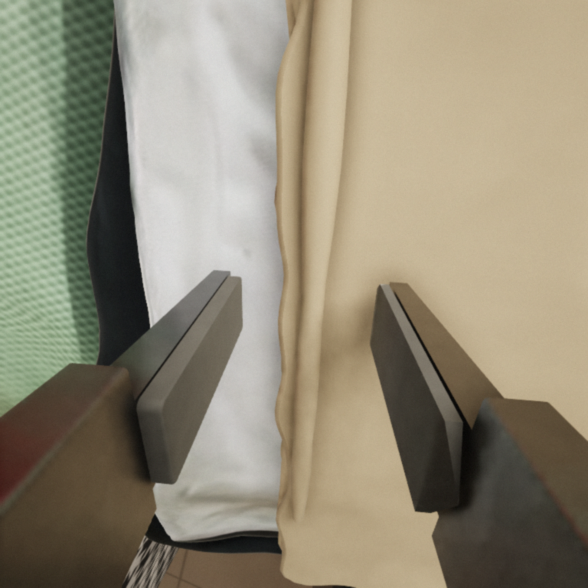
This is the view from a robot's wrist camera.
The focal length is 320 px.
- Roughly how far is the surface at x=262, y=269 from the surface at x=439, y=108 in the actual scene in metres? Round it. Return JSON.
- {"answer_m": 0.06}
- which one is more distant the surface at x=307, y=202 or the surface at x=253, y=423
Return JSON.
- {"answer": "surface at x=253, y=423"}
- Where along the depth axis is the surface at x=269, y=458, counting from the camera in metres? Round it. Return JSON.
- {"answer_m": 0.13}
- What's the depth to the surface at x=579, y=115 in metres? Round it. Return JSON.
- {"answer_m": 0.06}
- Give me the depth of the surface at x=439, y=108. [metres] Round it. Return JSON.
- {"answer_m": 0.07}
